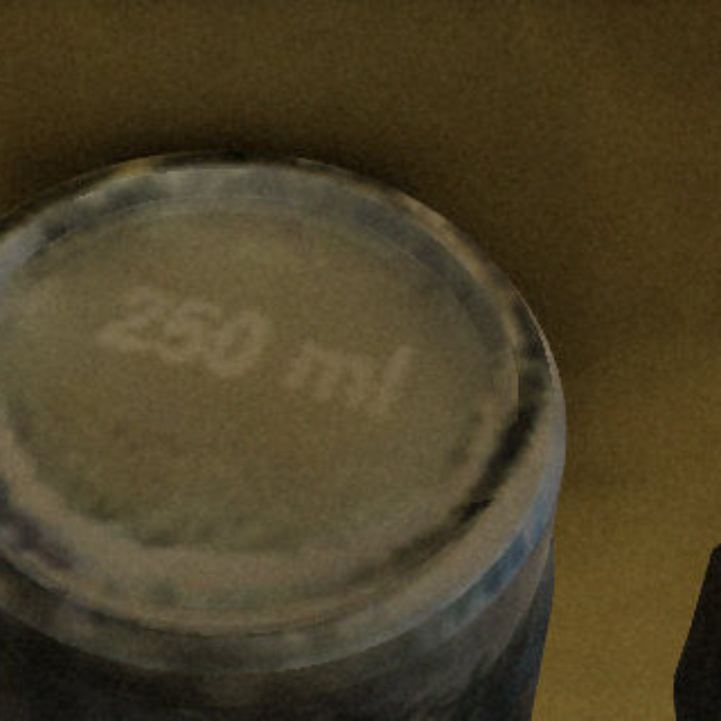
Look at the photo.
Give the depth of pixel (208, 158) relative to the camera. -> About 0.101 meters.
How far left or right of the fingertips is pixel (262, 154)? -> Right: 0.005 meters.
How far to go forward till I'm level with pixel (262, 154)? -> About 0.006 meters.
